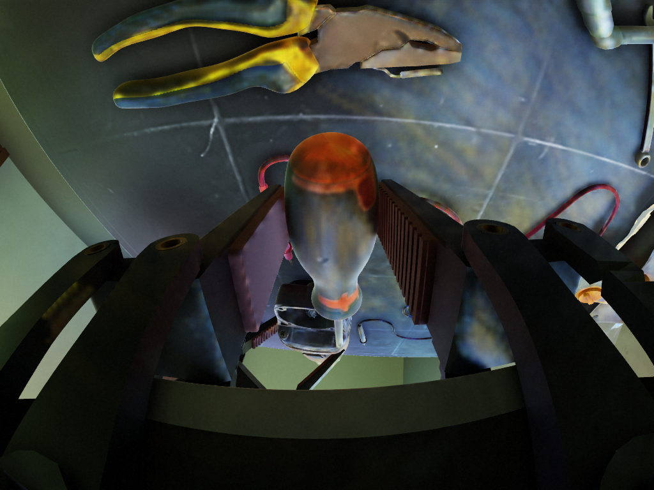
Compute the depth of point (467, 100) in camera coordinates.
Point (467, 100) has a depth from the camera of 129 mm.

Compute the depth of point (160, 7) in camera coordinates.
Point (160, 7) has a depth from the camera of 84 mm.

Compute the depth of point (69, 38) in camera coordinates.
Point (69, 38) has a depth from the camera of 95 mm.

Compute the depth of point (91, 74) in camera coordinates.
Point (91, 74) has a depth from the camera of 120 mm.

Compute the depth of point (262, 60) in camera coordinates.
Point (262, 60) has a depth from the camera of 108 mm.

